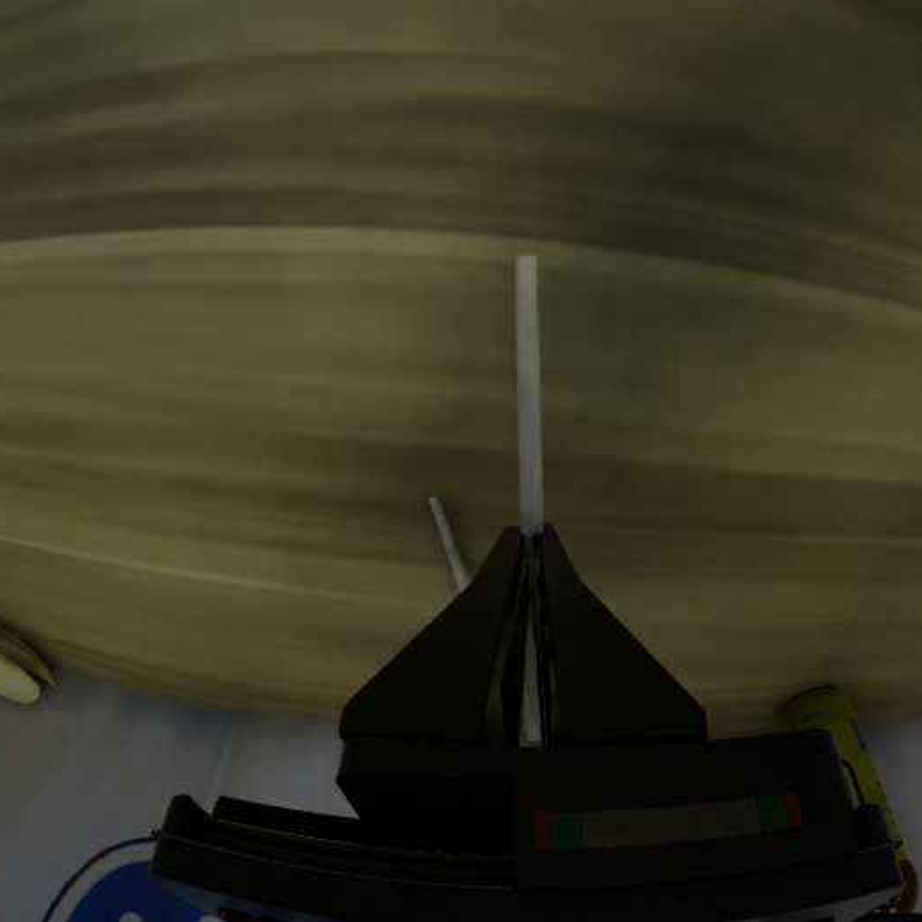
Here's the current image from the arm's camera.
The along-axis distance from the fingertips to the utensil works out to 1 inch.
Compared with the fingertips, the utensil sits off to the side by 14 inches left.
